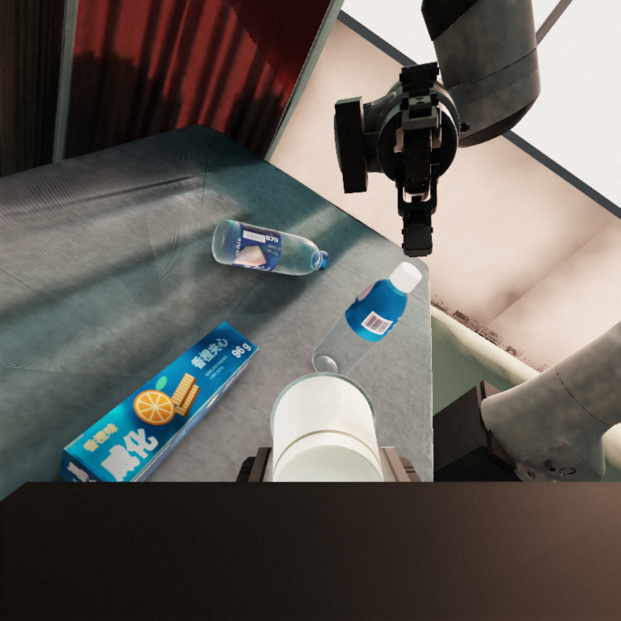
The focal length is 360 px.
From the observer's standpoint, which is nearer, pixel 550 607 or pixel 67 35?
pixel 550 607

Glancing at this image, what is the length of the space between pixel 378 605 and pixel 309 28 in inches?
38.79

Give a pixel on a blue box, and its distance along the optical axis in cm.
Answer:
(125,431), 29.9 cm

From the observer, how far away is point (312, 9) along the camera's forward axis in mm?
764

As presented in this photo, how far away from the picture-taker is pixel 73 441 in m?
0.28

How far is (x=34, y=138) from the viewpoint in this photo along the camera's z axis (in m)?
0.88

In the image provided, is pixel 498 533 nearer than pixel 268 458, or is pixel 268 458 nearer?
pixel 498 533

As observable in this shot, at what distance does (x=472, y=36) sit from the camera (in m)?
0.36

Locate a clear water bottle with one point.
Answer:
(279, 246)

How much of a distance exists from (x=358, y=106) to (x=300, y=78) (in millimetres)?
593

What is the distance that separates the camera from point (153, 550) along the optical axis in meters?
0.04

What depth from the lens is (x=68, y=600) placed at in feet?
0.10

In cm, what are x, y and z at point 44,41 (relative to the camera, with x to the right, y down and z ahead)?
(-58.1, -58.8, 79.0)

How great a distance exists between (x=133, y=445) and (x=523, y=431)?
56.1cm

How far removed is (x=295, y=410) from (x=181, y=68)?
1.00 m

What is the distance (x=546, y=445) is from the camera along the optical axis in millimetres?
547

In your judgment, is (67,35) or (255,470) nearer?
(255,470)

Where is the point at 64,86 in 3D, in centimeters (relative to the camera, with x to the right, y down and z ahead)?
(-66.0, -59.9, 96.8)

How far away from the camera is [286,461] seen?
16.4 cm
